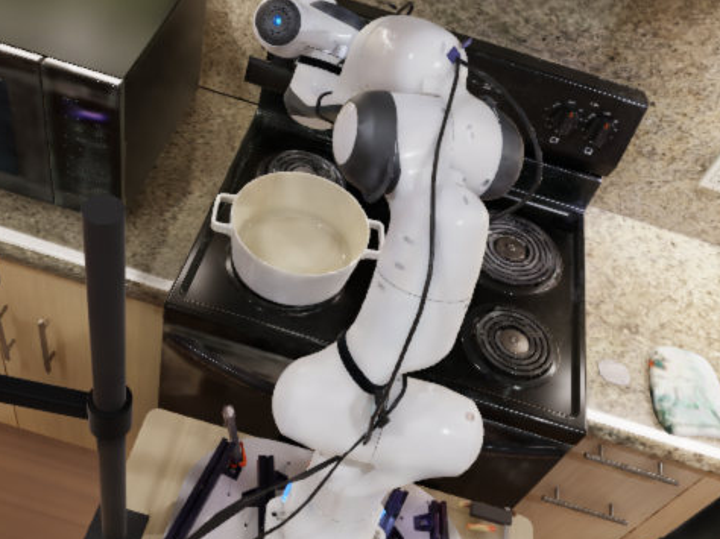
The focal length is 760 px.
Question: Say which is more distant from the camera: the cloth at column 685, row 412 or point column 104, row 334.
Answer: cloth at column 685, row 412

Question: point column 310, row 506 vs the white pot at column 293, row 257, which is further away
Answer: white pot at column 293, row 257

Question: From point column 532, row 398, how far is the cloth at column 685, row 412? I need it in metres. Number only.
Answer: 0.32

Question: I want to know how far the stove coil at column 506, row 245 is from the camera. I need it in metres. Number only.
Answer: 1.56

Question: Which of these two is further from the camera: point column 344, row 339, point column 227, row 164?
Answer: point column 227, row 164

